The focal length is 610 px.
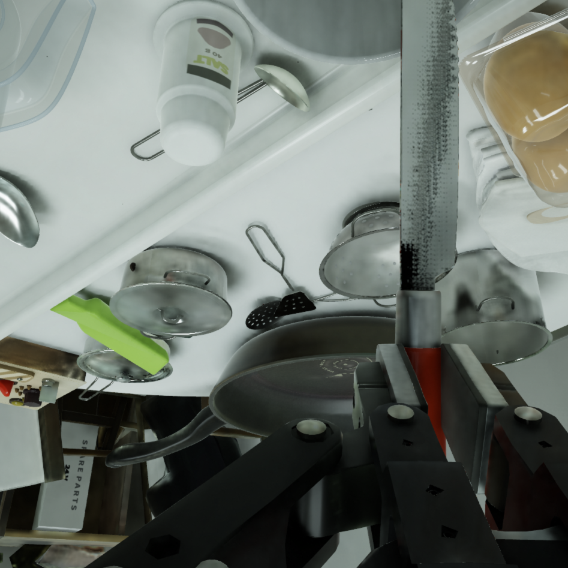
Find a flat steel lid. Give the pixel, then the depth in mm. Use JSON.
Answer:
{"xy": [183, 311], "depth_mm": 507}

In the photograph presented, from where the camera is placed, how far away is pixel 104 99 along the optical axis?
348 mm

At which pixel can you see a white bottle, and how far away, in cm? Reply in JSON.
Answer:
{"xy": [212, 60], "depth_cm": 28.1}

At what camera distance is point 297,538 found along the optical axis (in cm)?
11.9

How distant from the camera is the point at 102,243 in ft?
1.533

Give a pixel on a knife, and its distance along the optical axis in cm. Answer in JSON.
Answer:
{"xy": [435, 153], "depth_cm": 16.6}

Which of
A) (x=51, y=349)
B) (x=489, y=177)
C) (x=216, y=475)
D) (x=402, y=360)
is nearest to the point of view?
(x=216, y=475)

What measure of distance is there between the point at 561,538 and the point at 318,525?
4.3cm

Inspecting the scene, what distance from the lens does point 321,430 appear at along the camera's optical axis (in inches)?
4.56

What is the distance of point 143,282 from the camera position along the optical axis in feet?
1.540

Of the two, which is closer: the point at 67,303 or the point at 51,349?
the point at 67,303

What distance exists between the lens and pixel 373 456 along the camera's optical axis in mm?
114

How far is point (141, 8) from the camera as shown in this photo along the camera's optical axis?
0.296 metres

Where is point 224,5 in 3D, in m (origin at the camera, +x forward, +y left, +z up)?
(0.292, 0.029, 0.133)

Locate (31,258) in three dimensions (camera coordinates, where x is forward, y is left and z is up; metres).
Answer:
(0.505, 0.209, 0.021)

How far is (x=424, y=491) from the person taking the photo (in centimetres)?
9.1

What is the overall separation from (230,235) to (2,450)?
3.922 feet

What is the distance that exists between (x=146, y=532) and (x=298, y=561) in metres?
0.036

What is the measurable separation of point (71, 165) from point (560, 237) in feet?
1.117

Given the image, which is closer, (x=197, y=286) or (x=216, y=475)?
(x=216, y=475)

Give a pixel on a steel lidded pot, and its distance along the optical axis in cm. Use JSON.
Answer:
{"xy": [200, 276], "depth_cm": 48.6}
